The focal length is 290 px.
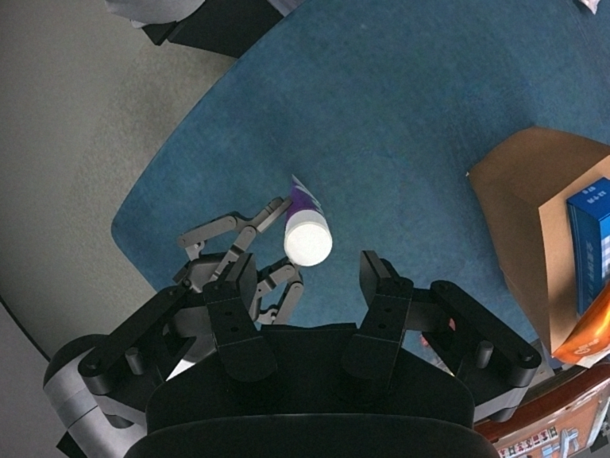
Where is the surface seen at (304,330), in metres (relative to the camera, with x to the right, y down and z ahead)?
(0.000, 0.032, 0.086)

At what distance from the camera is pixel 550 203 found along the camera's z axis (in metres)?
0.18

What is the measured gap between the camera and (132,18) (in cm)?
26.8

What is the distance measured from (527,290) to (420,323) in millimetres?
288

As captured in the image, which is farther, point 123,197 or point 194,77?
point 123,197

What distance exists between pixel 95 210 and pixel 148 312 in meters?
1.89

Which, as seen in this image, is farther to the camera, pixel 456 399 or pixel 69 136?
pixel 69 136

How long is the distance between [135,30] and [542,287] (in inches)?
64.82

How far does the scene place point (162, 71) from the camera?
1048 millimetres

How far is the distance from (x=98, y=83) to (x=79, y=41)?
34.8cm

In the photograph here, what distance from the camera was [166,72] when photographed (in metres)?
1.05

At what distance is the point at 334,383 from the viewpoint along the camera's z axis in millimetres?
62

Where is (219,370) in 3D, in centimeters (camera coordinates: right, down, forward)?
(-2.3, 3.7, 6.7)

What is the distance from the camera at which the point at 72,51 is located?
3.410 ft

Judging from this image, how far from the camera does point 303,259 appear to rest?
19.3cm

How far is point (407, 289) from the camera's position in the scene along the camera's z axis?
0.10 m

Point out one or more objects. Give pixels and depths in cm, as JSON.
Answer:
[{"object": "cardboard box", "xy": [533, 182], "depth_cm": 21.0}, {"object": "mahjong tiles", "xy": [541, 439], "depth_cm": 55.8}]

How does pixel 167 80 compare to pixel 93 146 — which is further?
pixel 93 146
